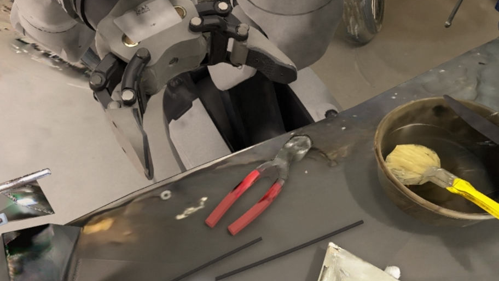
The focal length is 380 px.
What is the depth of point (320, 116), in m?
1.30
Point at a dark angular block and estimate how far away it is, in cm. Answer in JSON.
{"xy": [26, 267], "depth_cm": 44.9}
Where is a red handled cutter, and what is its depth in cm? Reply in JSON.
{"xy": [284, 156], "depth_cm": 54.3}
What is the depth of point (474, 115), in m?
0.44
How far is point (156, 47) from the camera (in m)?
0.26
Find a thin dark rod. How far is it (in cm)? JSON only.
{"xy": [321, 237], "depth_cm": 48.3}
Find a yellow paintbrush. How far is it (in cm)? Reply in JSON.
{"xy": [404, 168], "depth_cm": 49.4}
